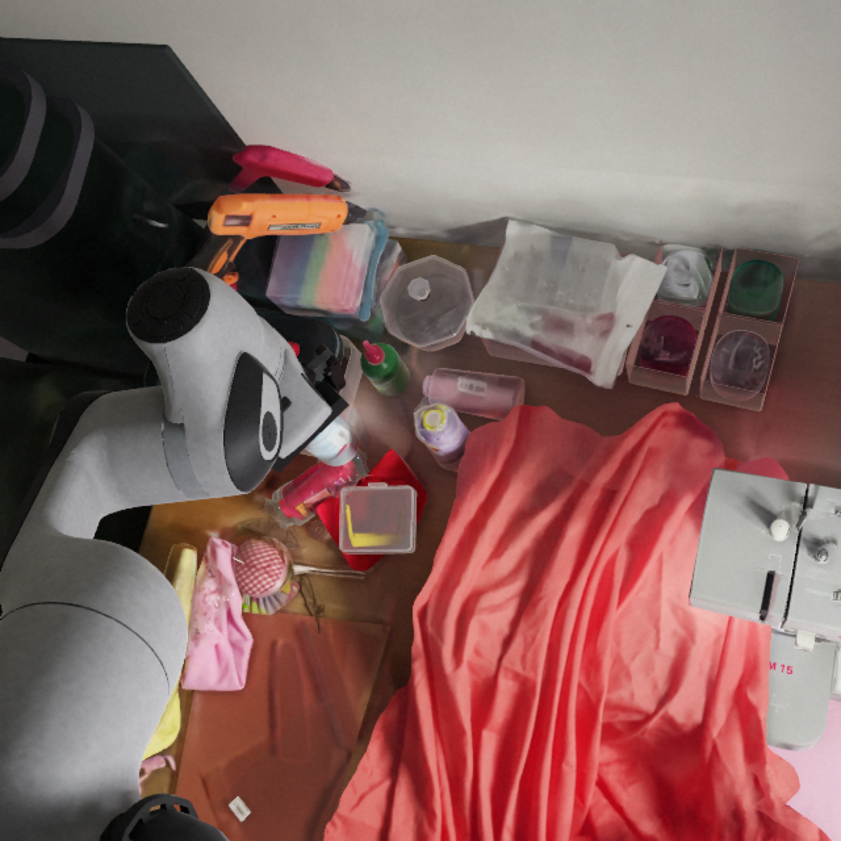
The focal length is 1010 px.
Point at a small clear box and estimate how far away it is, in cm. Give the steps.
Location: (389, 531)
Edge pixels: (339, 518), (416, 518)
Apparent size = 416 - 339 = 77 px
Actual size ~ 9.3 cm
Depth = focal length * actual size / apparent size = 1010 * 9.3 / 77 = 122.0 cm
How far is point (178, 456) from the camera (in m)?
0.77
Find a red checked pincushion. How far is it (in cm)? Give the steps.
Location: (255, 555)
Edge pixels: (264, 536), (264, 597)
Apparent size = 597 - 536 = 61 px
Actual size ~ 7.5 cm
Depth = focal length * actual size / apparent size = 1010 * 7.5 / 61 = 124.2 cm
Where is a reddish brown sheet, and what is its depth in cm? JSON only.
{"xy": [227, 720], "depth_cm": 121.0}
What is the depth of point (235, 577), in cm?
122.9
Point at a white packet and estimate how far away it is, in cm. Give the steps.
Location: (565, 283)
Edge pixels: (494, 270), (638, 329)
Apparent size = sqrt((638 - 494)**2 + (329 - 270)**2) = 156 px
Actual size ~ 18.3 cm
Depth = focal length * actual size / apparent size = 1010 * 18.3 / 156 = 118.5 cm
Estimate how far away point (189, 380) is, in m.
0.77
